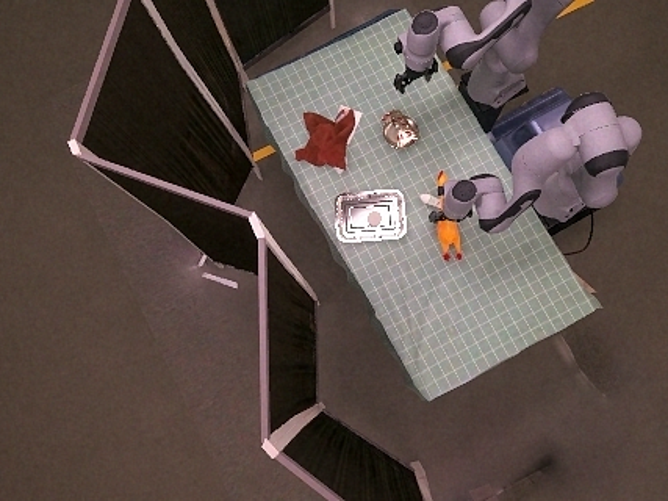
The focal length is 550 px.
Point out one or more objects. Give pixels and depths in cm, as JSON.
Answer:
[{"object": "orange rubber chicken", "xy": [445, 230], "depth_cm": 193.6}, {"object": "folding screen", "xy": [147, 119], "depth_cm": 162.7}, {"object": "reddish-brown cloth", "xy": [332, 146], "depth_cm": 203.6}, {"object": "metal tray", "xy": [384, 199], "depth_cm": 203.4}]

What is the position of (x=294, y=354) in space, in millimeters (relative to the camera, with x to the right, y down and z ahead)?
(-122, 325, 1725)

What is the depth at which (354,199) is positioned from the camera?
6.692 feet

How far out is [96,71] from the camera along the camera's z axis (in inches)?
52.15

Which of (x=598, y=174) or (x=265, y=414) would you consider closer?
(x=265, y=414)

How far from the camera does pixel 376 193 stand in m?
2.02

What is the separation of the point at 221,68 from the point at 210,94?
13.41 inches

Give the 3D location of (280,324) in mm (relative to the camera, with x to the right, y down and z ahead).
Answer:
(-139, 195, 1451)

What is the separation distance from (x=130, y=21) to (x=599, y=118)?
1199mm

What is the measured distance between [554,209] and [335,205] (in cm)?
78.0

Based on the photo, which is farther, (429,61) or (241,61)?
(241,61)

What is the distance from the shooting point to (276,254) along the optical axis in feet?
4.64

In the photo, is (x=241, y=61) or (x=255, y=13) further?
(x=241, y=61)

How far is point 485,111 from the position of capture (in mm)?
2086

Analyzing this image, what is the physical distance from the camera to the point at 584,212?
255.2cm

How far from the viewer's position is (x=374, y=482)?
61.95 inches

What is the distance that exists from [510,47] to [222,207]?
3.536 feet

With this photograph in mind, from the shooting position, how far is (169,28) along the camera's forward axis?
1.71 meters
